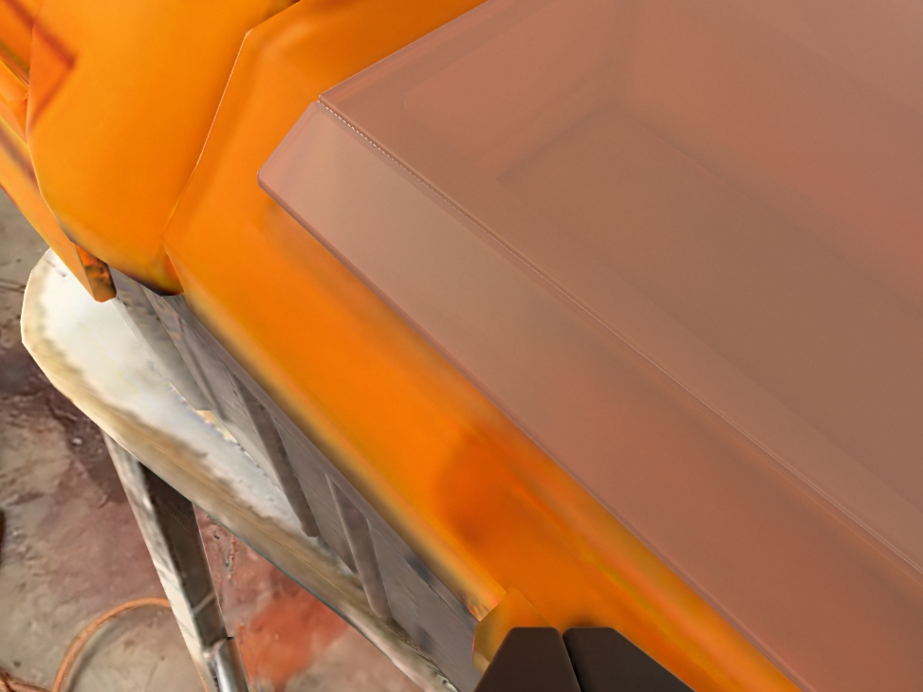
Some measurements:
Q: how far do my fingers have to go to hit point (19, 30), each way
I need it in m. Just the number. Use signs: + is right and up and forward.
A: (-0.079, 0.063, 0.084)
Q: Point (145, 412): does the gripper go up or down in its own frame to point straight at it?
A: down
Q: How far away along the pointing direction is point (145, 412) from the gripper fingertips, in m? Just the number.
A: 0.212
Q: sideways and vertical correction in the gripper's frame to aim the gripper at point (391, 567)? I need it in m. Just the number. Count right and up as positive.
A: (-0.022, -0.049)
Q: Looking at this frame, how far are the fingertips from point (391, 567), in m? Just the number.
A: 0.125
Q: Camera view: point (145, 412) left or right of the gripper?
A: left
